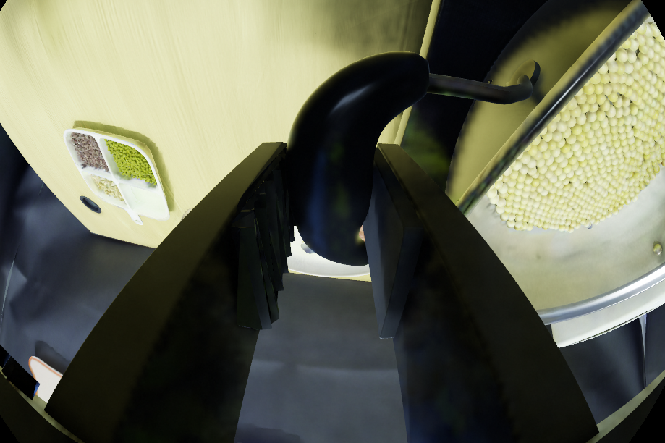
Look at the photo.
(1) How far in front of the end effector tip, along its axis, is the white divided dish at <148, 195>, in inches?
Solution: 8.5 inches.
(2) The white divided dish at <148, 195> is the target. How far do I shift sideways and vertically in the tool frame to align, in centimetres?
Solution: 26.9 centimetres to the left, 10.4 centimetres down.
